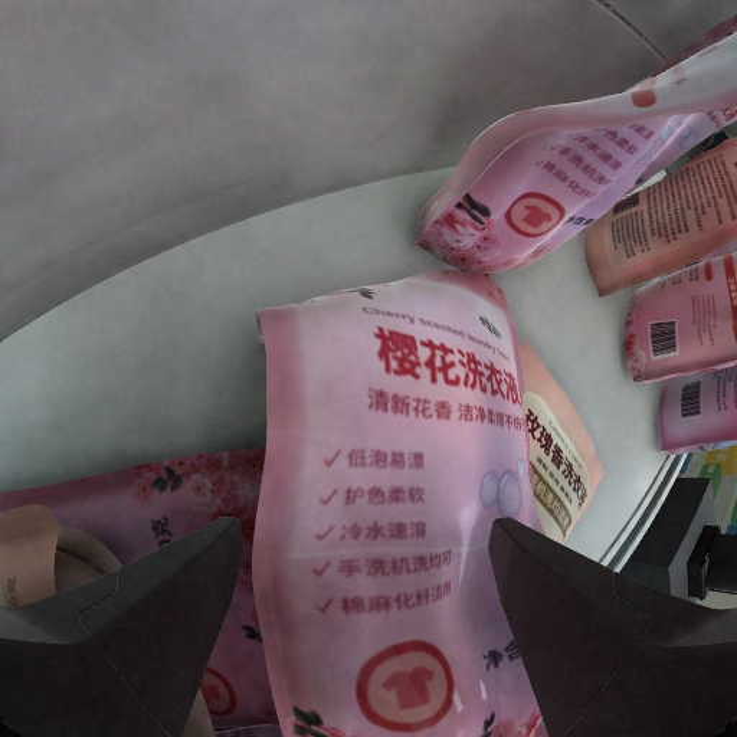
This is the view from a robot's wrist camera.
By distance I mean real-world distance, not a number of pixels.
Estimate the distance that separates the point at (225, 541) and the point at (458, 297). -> 11.8 centimeters
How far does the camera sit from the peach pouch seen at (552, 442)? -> 16.0 centimeters
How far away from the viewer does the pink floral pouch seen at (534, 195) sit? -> 11.8 centimeters
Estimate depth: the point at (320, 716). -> 5.6 centimeters
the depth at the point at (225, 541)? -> 7.0 centimeters
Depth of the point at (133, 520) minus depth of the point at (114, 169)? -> 2.4 centimeters
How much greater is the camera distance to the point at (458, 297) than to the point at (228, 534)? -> 6.9 centimeters
